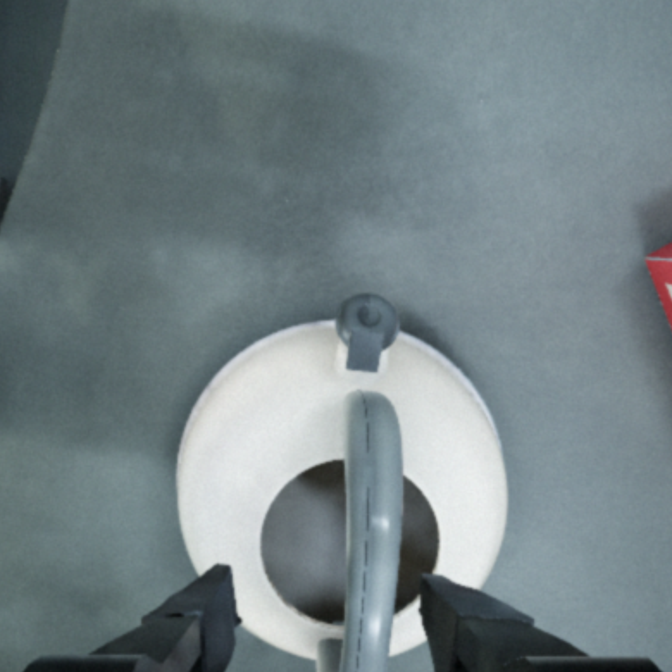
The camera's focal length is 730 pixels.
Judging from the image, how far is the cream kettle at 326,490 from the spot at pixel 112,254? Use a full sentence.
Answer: The Euclidean distance from the cream kettle at 326,490 to the spot at pixel 112,254 measures 12.4 centimetres.
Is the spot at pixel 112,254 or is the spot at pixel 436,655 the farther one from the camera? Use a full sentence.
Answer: Of the spot at pixel 112,254 and the spot at pixel 436,655, the one farther from the camera is the spot at pixel 112,254.
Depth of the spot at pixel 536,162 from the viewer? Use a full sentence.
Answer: The spot at pixel 536,162 is at a depth of 27.9 centimetres.
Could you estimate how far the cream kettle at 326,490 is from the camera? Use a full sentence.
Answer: The cream kettle at 326,490 is at a depth of 28.9 centimetres.
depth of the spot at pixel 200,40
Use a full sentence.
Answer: In this image, the depth of the spot at pixel 200,40 is roughly 26.8 centimetres.
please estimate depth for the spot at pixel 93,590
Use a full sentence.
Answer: The camera is separated from the spot at pixel 93,590 by 29.4 centimetres.
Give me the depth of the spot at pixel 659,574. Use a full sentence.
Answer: Seen from the camera, the spot at pixel 659,574 lies at a depth of 30.3 centimetres.
